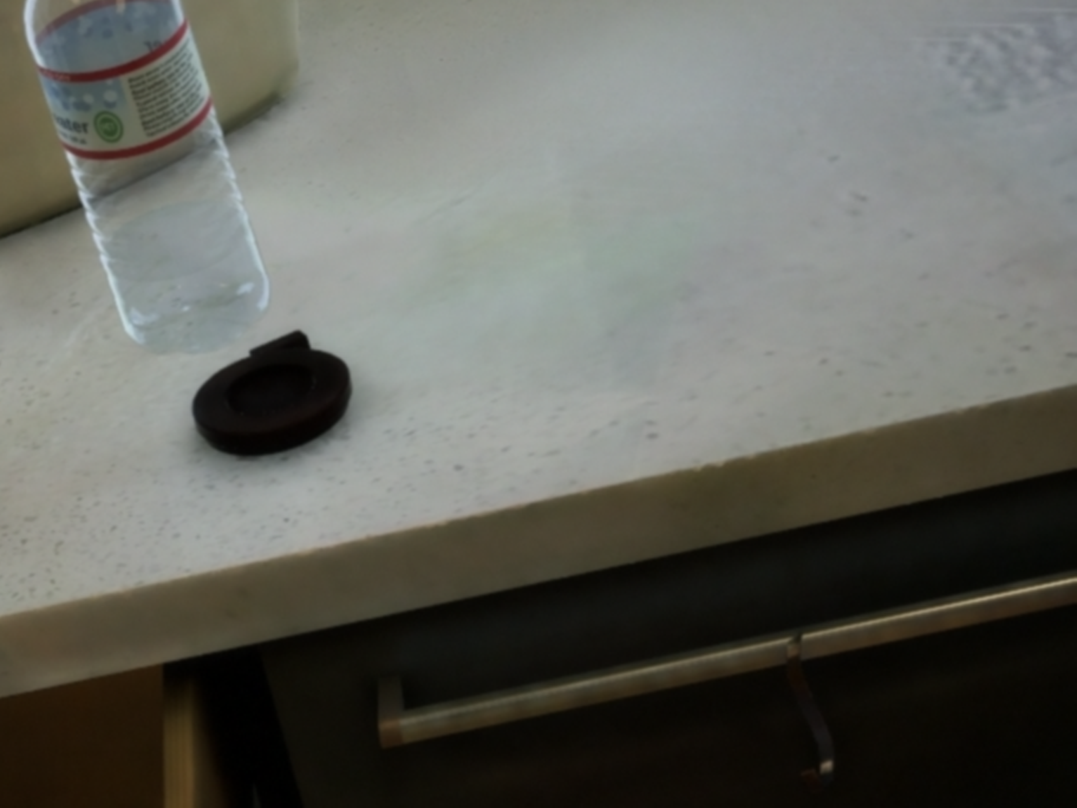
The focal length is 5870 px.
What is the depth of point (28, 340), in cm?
242.2
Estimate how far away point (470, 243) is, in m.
2.40
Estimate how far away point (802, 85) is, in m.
2.45
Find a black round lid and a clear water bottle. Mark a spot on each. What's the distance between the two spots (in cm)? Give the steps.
Black round lid: at (269, 389), depth ~ 231.5 cm
Clear water bottle: at (151, 182), depth ~ 232.9 cm
Difference in the image plane ~ 9.4 cm
Depth difference = 232.9 - 231.5 = 1.4 cm
Distance = sqrt(difference in the image plane**2 + depth difference**2) = sqrt(9.4**2 + 1.4**2) = 9.5 cm
